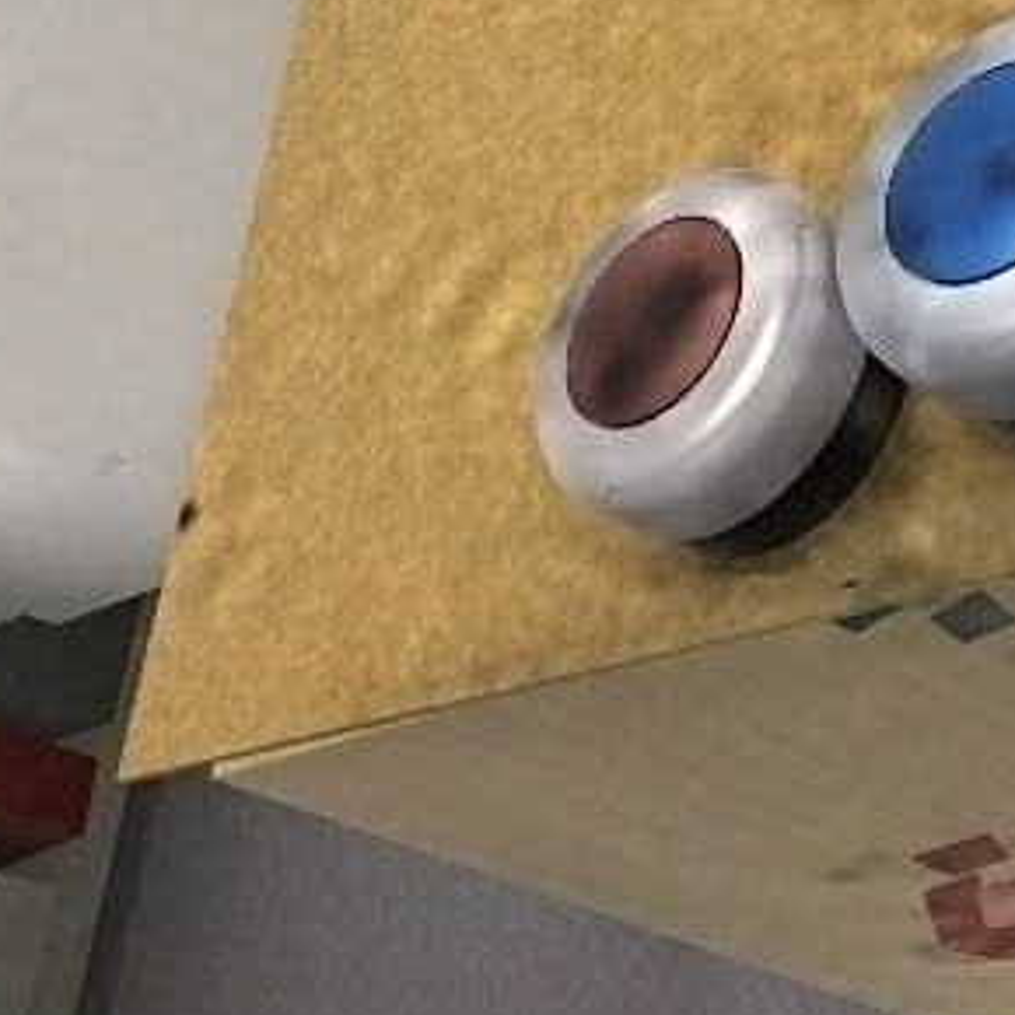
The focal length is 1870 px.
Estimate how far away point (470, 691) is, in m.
0.398
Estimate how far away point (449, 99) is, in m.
0.517
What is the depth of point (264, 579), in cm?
47.0
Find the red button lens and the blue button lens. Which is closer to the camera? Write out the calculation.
Red button lens: at (617, 379), depth ≈ 34.7 cm
Blue button lens: at (960, 218), depth ≈ 30.6 cm
Depths: 30.6 < 34.7
Answer: blue button lens
